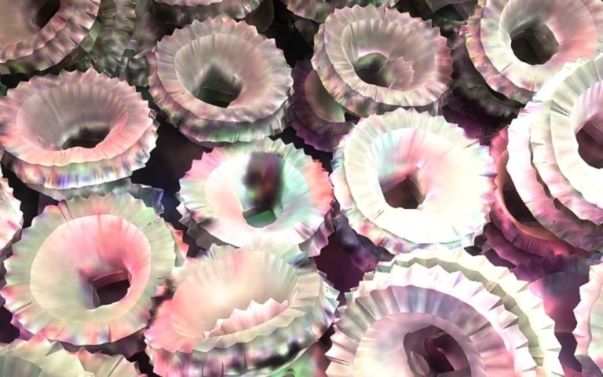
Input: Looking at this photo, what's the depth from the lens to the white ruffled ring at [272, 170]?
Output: Roughly 10.4 inches.
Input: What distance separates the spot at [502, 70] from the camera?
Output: Roughly 10.1 inches from the viewpoint.
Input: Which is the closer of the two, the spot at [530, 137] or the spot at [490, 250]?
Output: Closer: the spot at [530, 137]
